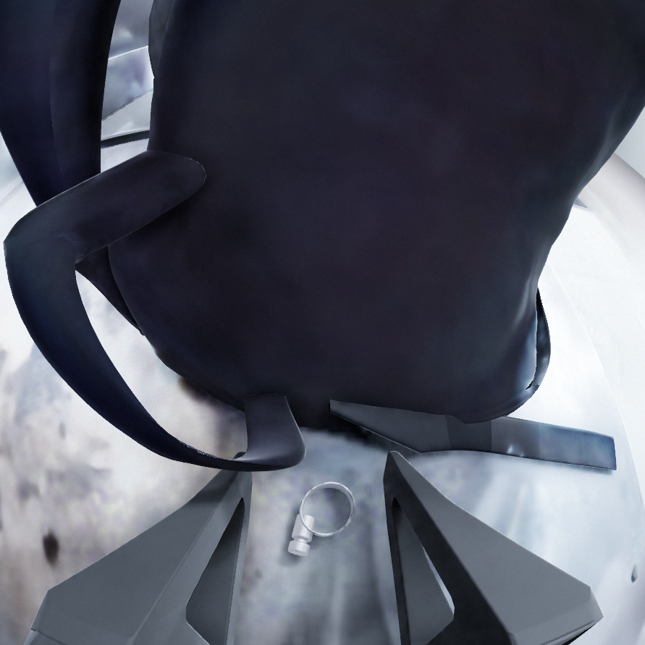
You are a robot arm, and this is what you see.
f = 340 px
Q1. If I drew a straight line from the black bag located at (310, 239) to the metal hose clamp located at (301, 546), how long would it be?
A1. 3.8 in.

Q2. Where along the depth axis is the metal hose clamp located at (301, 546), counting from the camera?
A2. 3.6 in.

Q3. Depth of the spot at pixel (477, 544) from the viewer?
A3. 2.0 in.

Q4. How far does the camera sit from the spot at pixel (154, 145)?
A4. 3.5 in.

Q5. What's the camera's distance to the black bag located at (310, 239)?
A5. 3.8 in.

